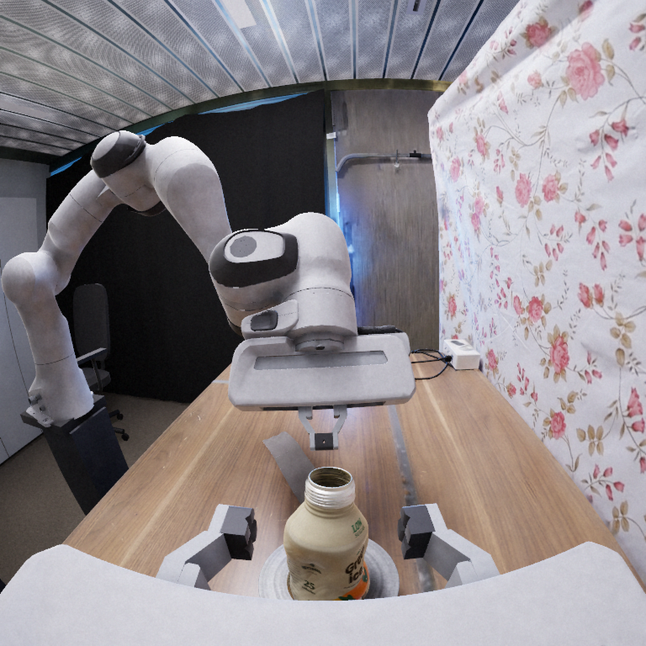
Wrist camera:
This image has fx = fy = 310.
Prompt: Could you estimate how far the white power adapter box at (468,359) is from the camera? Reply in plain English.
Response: From where the picture was taken, the white power adapter box at (468,359) is about 78.7 cm away.

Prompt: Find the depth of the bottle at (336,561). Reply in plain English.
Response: Along the camera's viewing axis, the bottle at (336,561) is 18.3 cm out.

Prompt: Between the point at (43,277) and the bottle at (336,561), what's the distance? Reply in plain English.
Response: From the point at (43,277) to the bottle at (336,561) it is 69.2 cm.

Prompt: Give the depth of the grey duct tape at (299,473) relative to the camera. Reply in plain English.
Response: Seen from the camera, the grey duct tape at (299,473) lies at a depth of 44.3 cm.

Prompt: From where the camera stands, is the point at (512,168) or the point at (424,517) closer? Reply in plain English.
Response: In the depth comparison of the point at (512,168) and the point at (424,517), the closer one is the point at (424,517).

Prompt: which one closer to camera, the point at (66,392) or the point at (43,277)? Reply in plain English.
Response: Measured from the camera, the closer of the point at (66,392) and the point at (43,277) is the point at (43,277).

